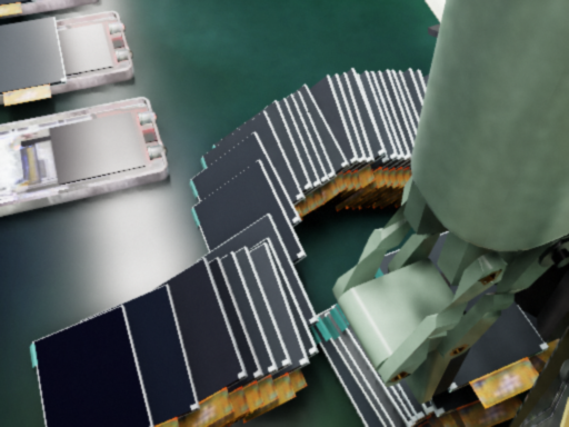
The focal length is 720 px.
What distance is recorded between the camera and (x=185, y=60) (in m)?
0.44

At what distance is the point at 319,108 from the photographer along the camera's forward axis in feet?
1.25

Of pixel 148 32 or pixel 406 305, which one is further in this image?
pixel 148 32

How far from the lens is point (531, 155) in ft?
0.44

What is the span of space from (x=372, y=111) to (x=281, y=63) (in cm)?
9.1

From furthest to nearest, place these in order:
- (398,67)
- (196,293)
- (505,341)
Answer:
(398,67), (196,293), (505,341)

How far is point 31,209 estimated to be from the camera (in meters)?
0.36

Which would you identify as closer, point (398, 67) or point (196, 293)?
point (196, 293)

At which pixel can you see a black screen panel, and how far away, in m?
(102, 349), 0.310 m

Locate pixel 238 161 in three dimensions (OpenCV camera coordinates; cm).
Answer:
(-2.3, -2.6, 36.6)

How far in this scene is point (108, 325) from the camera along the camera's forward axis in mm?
316

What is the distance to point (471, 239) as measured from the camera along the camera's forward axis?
0.527 ft

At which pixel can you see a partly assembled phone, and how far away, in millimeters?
(97,157), 379 millimeters

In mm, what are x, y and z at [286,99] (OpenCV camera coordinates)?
(1, -60, 381)

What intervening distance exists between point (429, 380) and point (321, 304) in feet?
0.34

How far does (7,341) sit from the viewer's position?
322 mm

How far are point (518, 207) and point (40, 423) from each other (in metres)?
0.23

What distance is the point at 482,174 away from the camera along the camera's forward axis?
144 millimetres

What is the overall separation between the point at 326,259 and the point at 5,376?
15.4cm
